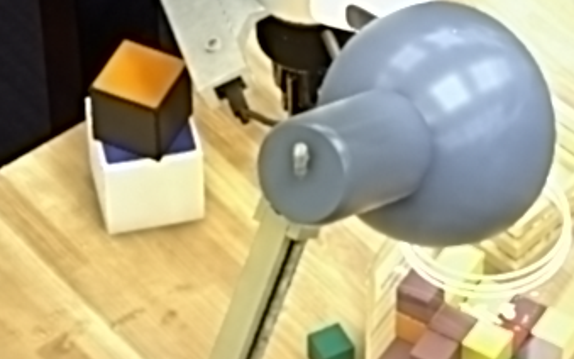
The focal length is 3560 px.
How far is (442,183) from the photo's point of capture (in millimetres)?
2002

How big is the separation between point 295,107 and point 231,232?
0.391ft

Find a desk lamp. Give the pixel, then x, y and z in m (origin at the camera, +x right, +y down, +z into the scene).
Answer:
(442, 138), at (0.087, -0.023, 1.994)

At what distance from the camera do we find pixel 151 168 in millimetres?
2514

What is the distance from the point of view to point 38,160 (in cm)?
260.7

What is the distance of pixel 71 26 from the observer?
2869 millimetres

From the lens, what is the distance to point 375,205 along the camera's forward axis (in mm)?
1966

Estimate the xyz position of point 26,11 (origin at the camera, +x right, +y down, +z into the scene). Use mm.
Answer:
(-271, -175, 3720)

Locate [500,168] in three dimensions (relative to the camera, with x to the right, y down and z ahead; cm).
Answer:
(12.0, -0.6, 200.9)

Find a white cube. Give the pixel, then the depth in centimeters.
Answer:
(134, 207), 254.0 centimeters

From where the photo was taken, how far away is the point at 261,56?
267.5cm

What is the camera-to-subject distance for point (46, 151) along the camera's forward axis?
261.3cm

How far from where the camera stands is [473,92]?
200.0 centimetres
